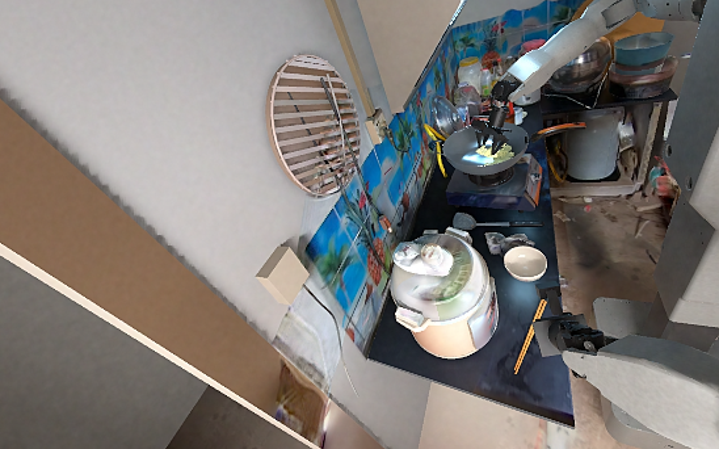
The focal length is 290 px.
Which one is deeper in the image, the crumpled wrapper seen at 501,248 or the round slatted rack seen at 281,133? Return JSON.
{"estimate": "crumpled wrapper"}
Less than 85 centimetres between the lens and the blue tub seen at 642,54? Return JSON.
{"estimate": false}
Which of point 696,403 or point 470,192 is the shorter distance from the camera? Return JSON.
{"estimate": "point 696,403"}
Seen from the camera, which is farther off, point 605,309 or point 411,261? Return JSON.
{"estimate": "point 605,309"}
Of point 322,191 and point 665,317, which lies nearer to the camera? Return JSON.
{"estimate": "point 322,191"}
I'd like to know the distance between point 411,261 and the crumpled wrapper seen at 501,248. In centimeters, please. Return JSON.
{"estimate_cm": 43.9}
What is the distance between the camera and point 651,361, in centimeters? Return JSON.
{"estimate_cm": 35.6}
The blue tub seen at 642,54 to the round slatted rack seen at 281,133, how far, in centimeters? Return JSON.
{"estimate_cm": 184.7}
